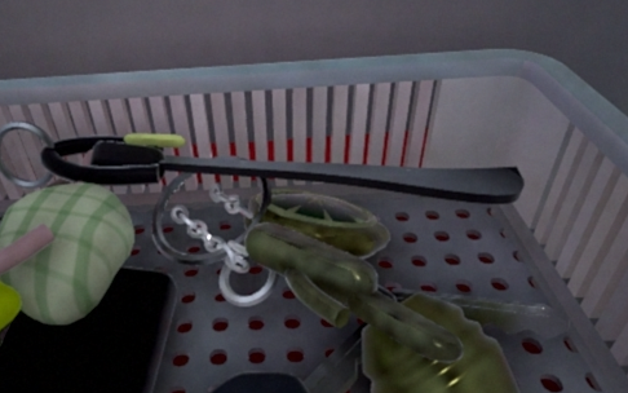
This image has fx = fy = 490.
Of the spot at pixel column 610, row 335 and the spot at pixel column 175, row 181, the camera is farther from the spot at pixel column 175, row 181.
Taking depth into account, the spot at pixel column 580, row 257 and the spot at pixel column 13, row 220 are 5.2 inches apart.
The camera is separated from the spot at pixel column 13, row 220 by 4.0 inches.
In camera coordinates, the spot at pixel column 580, row 257 has a depth of 5.0 inches.
The distance from the spot at pixel column 145, row 1 to the spot at pixel column 451, row 353 is 6.0 inches.
